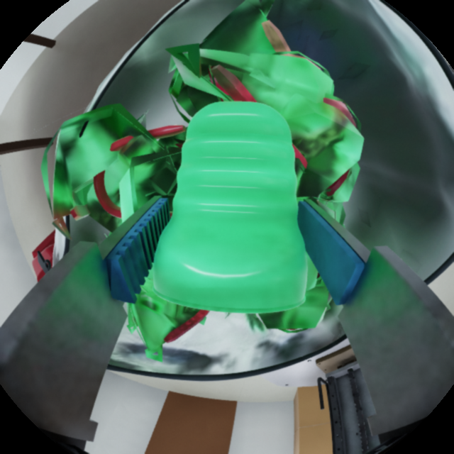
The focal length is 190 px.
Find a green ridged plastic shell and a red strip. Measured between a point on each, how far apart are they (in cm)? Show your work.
Green ridged plastic shell: at (232, 197), depth: about 7.4 cm
Red strip: at (112, 207), depth: about 12.1 cm
Offset in the image plane: about 8.6 cm
Depth offset = 12.1 - 7.4 = 4.7 cm
Straight-line distance = sqrt(offset in the image plane^2 + depth offset^2) = sqrt(8.6^2 + 4.7^2) = 9.8 cm
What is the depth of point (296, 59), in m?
0.065
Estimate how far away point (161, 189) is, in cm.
11.6
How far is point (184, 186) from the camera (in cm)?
8.3
